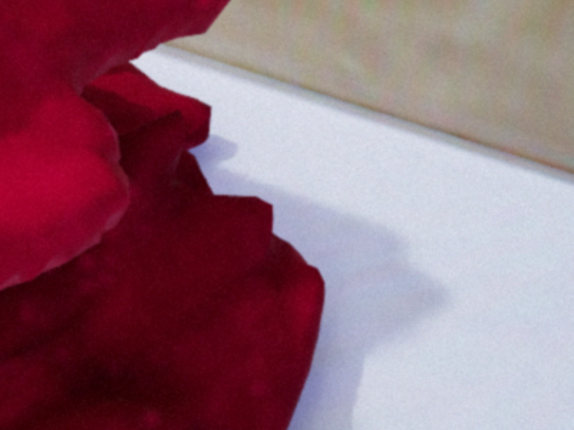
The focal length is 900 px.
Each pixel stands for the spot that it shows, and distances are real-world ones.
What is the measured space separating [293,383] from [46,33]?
85 mm

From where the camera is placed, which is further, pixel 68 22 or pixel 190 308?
pixel 190 308

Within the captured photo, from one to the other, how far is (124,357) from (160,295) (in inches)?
0.58

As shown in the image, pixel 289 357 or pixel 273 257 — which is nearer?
pixel 289 357

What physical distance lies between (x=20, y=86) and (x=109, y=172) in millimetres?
19

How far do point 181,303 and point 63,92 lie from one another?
6.3 centimetres

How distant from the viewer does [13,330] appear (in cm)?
18.1

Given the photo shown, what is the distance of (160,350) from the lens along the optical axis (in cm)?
19.2

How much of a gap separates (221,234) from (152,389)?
3.6cm

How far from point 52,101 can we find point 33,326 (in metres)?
0.06

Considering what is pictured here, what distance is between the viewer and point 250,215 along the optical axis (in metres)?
0.20

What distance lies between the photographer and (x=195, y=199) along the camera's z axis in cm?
19.8

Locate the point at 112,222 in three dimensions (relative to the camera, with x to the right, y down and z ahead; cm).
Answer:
(-2.7, 0.1, 14.6)

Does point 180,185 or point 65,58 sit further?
point 180,185

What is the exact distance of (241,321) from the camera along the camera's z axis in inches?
7.63

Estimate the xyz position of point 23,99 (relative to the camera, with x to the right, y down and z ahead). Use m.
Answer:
(-0.040, -0.018, 0.144)

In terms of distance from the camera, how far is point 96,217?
137 mm

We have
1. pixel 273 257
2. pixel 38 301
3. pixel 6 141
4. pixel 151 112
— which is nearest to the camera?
pixel 6 141

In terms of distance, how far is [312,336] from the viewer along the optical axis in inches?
7.89

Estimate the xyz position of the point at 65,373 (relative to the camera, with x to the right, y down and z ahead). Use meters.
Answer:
(-0.044, 0.031, 0.185)

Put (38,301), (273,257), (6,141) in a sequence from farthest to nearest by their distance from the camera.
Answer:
(273,257) > (38,301) > (6,141)

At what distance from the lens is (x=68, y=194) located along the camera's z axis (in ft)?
0.45

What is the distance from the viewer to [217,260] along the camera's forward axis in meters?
0.20
